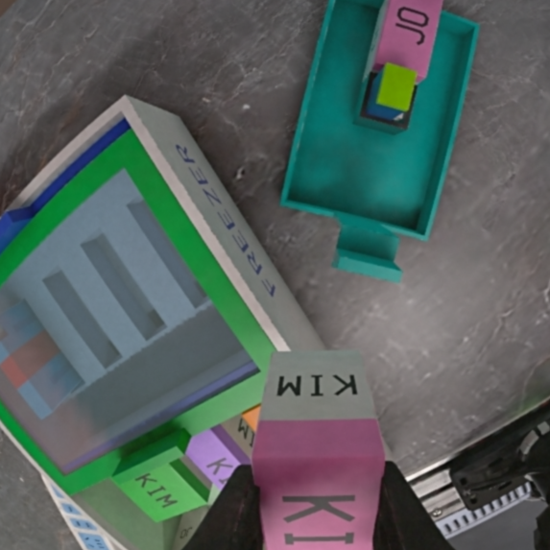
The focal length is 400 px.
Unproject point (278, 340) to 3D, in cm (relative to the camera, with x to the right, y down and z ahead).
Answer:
(0.2, 3.4, 20.5)

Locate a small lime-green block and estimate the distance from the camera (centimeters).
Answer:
(388, 98), 18.1 centimeters

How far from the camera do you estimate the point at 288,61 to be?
0.827ft

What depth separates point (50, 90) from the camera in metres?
0.27

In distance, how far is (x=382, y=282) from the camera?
11.25 inches

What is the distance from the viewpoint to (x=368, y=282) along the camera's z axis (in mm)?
287

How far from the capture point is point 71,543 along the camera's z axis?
0.40m

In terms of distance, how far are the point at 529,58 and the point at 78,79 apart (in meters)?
0.34

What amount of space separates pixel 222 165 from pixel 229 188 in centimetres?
1.7

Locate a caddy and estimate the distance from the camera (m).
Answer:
(331,166), 0.265 m

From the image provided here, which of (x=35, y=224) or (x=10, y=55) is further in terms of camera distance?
(x=10, y=55)

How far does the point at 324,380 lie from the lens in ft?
0.36

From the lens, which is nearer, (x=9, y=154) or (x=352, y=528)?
(x=352, y=528)

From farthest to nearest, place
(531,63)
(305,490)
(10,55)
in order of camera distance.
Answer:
(10,55) → (531,63) → (305,490)

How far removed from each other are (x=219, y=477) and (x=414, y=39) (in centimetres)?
30.7

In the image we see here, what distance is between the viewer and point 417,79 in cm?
20.4

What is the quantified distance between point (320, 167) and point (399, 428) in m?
0.23

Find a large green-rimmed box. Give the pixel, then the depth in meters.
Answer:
[122,365], 0.217 meters

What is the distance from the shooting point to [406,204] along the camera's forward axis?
0.875ft

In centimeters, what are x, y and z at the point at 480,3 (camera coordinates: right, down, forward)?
(14.5, -21.3, 22.7)
